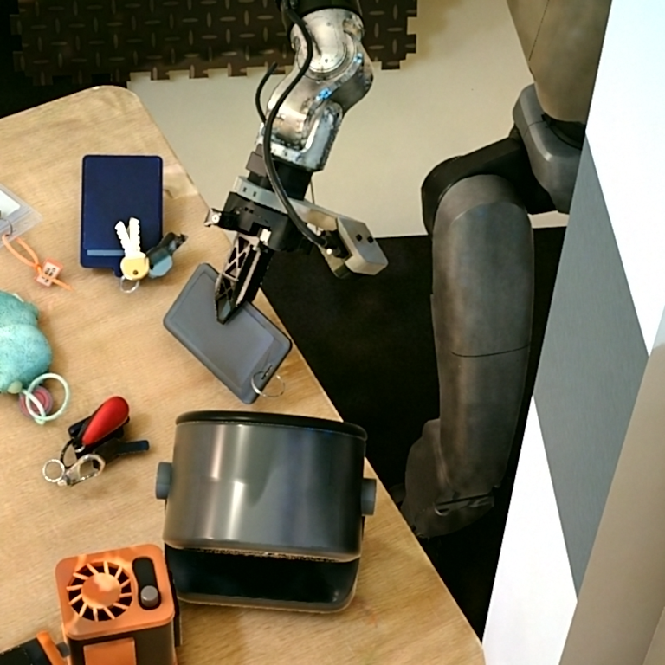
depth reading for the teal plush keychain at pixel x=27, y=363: 1.63 m.
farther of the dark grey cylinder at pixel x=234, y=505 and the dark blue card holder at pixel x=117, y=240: The dark blue card holder.
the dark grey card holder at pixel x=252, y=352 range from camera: 1.62 m.
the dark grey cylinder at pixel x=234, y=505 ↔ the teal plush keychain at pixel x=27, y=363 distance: 0.30 m.
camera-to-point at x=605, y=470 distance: 1.08 m.
